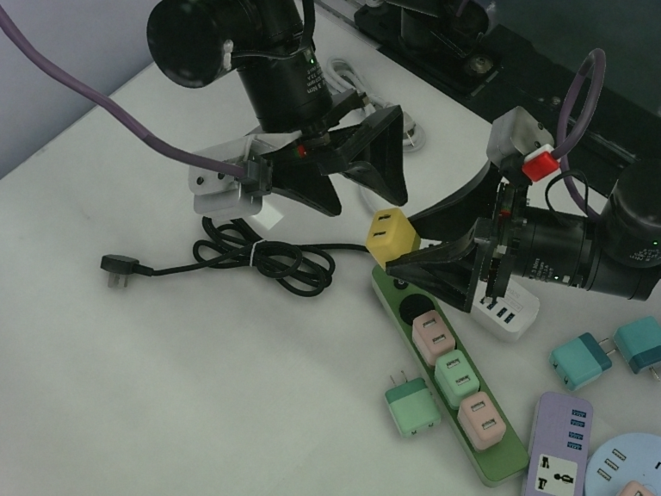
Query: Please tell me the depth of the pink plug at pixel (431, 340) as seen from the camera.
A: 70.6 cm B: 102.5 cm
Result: A
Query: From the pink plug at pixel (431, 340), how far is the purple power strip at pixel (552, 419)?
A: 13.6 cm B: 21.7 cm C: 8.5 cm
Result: A
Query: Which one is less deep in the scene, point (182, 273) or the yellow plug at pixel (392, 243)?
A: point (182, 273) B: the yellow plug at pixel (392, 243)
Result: B
